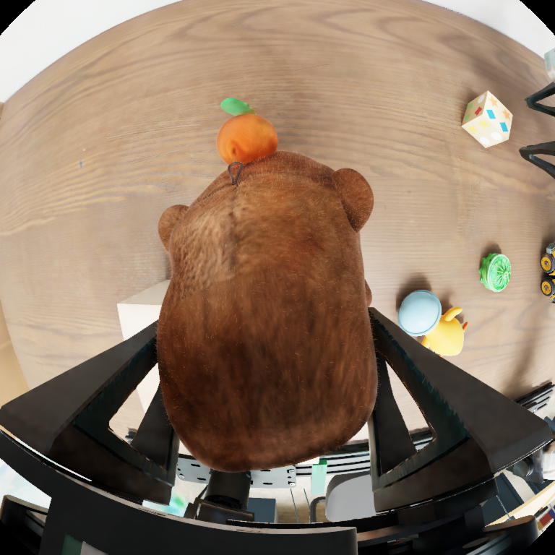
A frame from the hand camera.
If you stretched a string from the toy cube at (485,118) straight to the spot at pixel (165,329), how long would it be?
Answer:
~36.7 centimetres
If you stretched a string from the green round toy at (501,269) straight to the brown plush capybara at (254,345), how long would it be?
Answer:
~34.8 centimetres
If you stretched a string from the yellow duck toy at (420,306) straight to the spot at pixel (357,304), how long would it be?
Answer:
~21.9 centimetres
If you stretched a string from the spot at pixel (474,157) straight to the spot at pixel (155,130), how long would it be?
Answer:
~41.8 centimetres
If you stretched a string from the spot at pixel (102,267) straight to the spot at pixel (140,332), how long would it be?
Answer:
~30.3 centimetres
